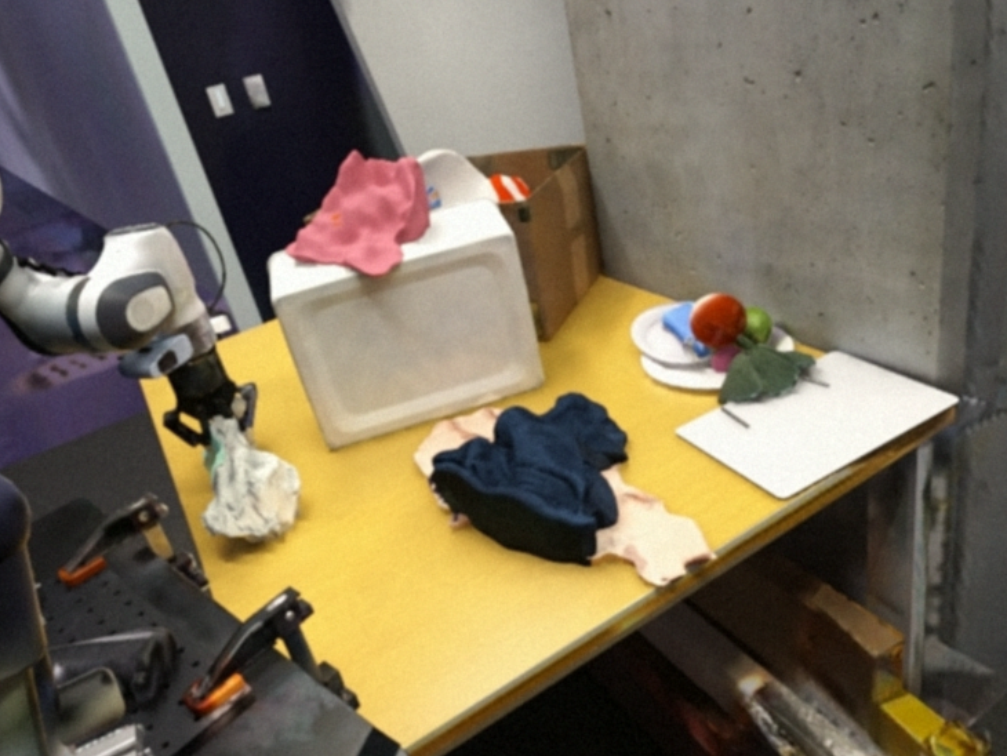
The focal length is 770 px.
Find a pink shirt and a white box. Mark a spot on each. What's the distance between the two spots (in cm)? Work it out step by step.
Pink shirt: pixel (367, 215), depth ≈ 114.1 cm
White box: pixel (377, 384), depth ≈ 119.2 cm
Difference in the image plane ≈ 25.0 cm
Depth difference = 119.2 - 114.1 = 5.1 cm
Straight-line distance = √(difference in the image plane² + depth difference²) = √(25.0² + 5.1²) = 25.5 cm
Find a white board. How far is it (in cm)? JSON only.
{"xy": [802, 451], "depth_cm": 95.9}
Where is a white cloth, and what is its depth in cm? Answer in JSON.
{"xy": [269, 489], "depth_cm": 103.5}
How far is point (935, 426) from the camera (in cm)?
99.5
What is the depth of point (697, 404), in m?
1.112
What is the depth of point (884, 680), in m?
1.098
